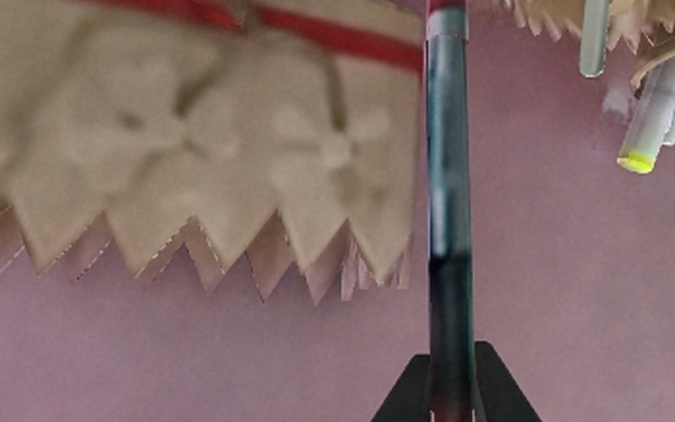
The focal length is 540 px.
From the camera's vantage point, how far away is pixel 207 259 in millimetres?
205

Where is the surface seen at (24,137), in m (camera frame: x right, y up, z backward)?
(-0.070, 0.019, -0.143)

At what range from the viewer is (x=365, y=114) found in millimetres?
162

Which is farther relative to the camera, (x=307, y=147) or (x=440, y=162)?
(x=307, y=147)

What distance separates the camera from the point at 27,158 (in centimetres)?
14.3

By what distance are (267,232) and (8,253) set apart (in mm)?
75

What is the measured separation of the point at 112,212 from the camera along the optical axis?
0.476ft

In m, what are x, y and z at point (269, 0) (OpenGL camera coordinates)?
(-0.018, 0.062, -0.157)

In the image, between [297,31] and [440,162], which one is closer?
[440,162]

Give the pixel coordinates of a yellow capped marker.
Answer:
(635,145)

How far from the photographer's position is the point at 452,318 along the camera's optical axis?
0.356 feet

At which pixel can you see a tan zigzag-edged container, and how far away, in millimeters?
(286, 120), 155 millimeters

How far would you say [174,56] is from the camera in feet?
0.49

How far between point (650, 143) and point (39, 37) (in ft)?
0.74

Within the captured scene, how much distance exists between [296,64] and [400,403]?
102 mm

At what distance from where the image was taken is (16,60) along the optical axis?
144 millimetres

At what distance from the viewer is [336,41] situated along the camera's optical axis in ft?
0.53

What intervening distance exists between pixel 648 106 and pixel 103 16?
8.45 inches
